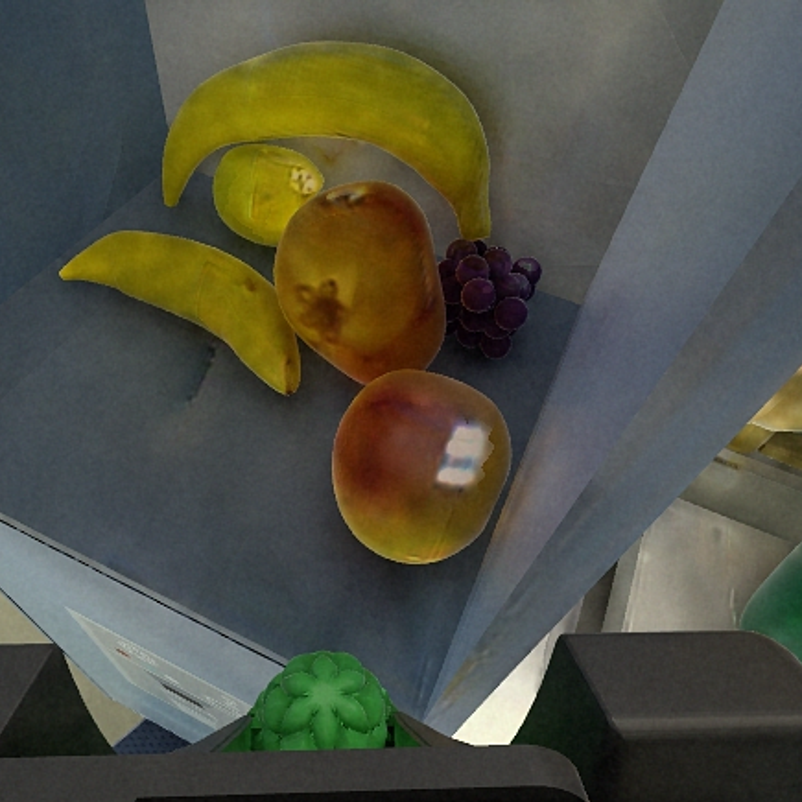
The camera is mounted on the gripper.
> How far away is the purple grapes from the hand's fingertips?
20.3 centimetres
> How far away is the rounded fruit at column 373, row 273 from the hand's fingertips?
15.9 centimetres
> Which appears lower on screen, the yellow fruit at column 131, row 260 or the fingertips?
the fingertips
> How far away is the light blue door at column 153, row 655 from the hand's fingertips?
20.5 centimetres
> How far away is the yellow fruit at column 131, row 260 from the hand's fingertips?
22.8 centimetres
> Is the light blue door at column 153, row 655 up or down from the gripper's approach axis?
down
